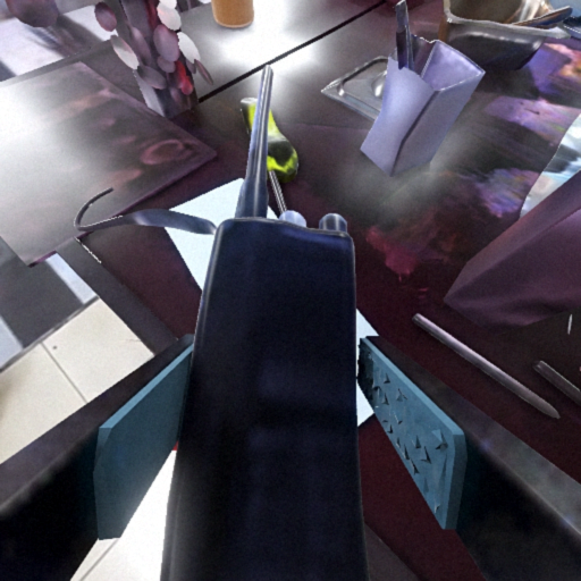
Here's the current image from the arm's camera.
Camera-to-leafy garland located at <173, 66> range? 11.6 in.
the depth at the black walkie talkie located at <264, 347>? 2.9 in.
Tell me the distance from the viewpoint to the white pen holder located at <431, 97>. 9.0 in.
what is distance of the spot at <115, 199> to the camera 11.0 in.
Using depth, how far is the dark narrow utensil located at <403, 42> from the white pen holder located at <431, 97>? 2.0 in.
Can you tell how far the dark narrow utensil located at <403, 42> is from the camera? 8.5 in.
How long would a straight line from the black walkie talkie located at <264, 347> to the leafy garland located at <173, 66> be? 14.8 in.
